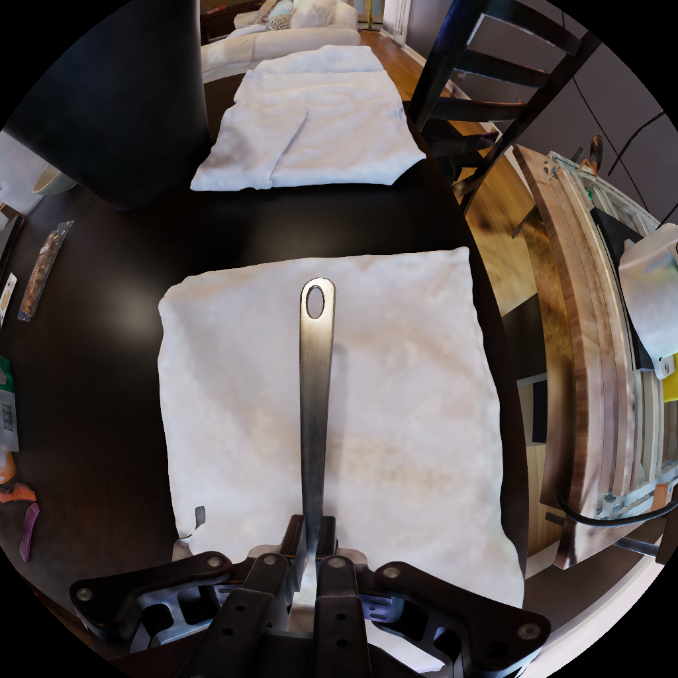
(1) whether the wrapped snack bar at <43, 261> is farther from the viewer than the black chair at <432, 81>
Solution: No.
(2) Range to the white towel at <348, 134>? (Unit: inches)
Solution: 10.0 in.
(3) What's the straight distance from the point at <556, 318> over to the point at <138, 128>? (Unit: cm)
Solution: 49.0 cm.
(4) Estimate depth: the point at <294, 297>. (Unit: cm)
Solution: 19.6 cm.
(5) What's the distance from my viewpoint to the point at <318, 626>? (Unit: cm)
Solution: 3.9 cm.
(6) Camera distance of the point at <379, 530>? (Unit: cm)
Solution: 14.1 cm.
